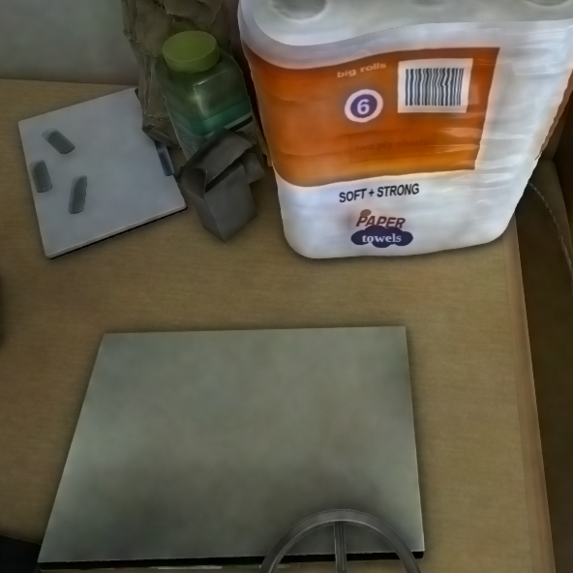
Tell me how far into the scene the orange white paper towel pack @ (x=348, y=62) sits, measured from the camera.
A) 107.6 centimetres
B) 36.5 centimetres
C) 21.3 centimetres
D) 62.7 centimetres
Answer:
B
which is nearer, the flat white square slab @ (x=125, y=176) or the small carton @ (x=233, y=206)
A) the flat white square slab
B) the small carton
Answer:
B
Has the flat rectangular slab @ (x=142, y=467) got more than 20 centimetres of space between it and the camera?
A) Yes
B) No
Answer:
A
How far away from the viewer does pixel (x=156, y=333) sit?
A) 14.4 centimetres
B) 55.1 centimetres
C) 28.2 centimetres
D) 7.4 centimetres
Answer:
B
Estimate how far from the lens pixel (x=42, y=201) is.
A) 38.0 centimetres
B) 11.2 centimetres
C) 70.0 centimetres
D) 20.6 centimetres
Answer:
C
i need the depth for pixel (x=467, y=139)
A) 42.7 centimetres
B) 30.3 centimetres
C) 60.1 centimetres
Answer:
A
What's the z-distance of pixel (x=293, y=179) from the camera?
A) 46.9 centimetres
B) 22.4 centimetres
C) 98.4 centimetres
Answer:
A
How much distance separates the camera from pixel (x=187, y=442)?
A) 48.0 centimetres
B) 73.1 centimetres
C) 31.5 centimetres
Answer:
A
